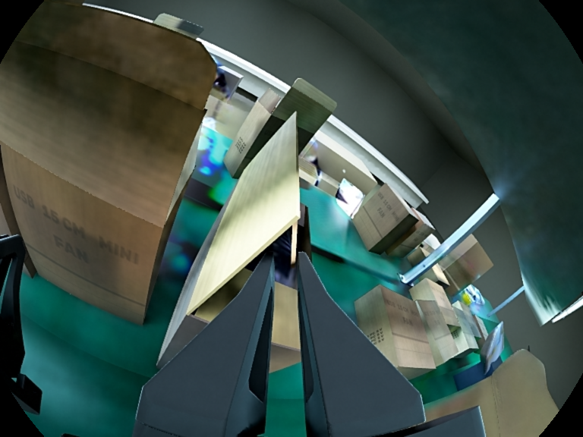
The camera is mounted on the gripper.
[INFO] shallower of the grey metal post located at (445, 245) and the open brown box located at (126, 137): The open brown box.
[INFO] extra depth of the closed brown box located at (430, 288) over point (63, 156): 69.0 cm.
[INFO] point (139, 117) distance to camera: 8.7 cm.
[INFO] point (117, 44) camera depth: 5.3 cm.
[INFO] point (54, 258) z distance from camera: 15.8 cm.
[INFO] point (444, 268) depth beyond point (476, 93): 91.4 cm.
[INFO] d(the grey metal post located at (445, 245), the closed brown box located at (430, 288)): 18.9 cm.
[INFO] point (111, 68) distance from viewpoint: 6.5 cm.
